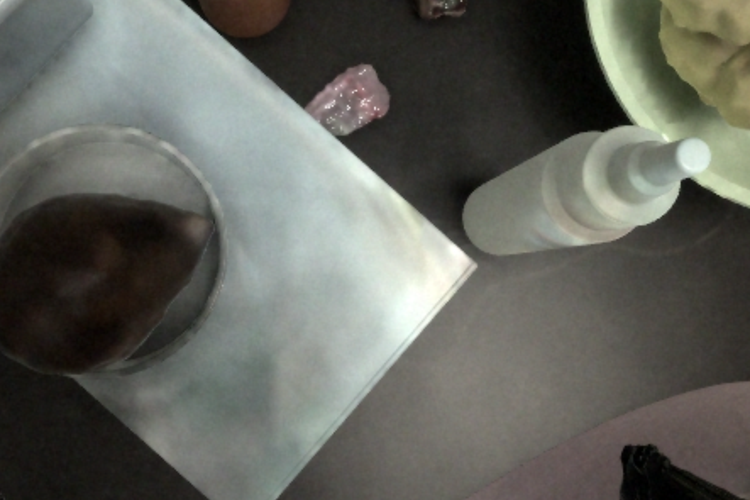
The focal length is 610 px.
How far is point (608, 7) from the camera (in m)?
0.277
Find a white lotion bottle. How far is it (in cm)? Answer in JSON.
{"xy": [612, 195], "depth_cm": 17.2}
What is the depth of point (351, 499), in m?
0.287
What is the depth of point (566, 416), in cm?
29.3
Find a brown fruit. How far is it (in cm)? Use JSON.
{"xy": [122, 275], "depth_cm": 13.3}
